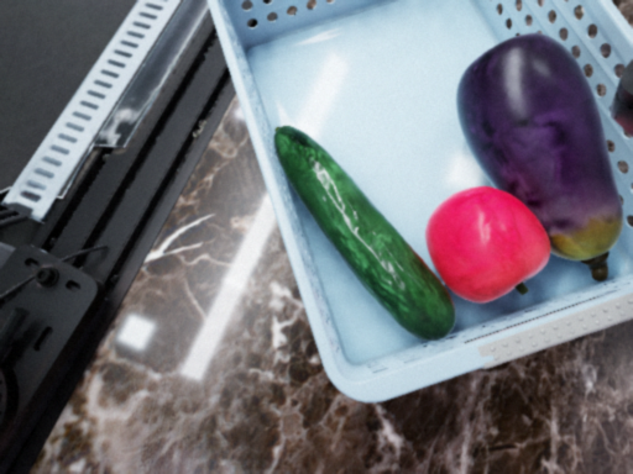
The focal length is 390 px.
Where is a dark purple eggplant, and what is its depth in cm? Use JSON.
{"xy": [507, 112], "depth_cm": 22.1}
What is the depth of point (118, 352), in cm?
26.4
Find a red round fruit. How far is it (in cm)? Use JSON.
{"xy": [482, 236], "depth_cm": 20.2}
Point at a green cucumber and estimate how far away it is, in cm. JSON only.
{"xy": [352, 215], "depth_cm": 23.9}
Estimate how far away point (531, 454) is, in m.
0.23
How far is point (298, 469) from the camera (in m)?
0.23
